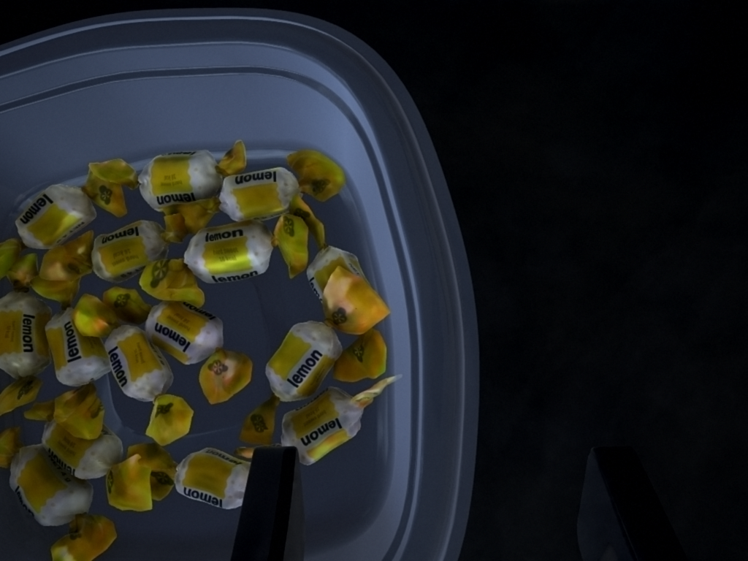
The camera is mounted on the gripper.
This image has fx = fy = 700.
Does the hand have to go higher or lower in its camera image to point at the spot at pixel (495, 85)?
up
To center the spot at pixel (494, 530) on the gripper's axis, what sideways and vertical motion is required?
right 2.4cm, then down 7.3cm
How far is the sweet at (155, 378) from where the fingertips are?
11.9cm
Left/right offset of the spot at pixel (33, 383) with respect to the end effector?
left 11.9cm
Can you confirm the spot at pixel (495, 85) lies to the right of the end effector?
yep
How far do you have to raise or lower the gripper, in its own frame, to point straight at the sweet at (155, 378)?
down 3.7cm
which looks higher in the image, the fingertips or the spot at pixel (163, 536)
the fingertips
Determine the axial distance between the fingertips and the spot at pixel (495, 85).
13.7cm
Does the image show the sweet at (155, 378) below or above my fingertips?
above
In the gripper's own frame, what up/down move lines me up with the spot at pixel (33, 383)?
down 4.4cm
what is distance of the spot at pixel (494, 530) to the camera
20.5cm
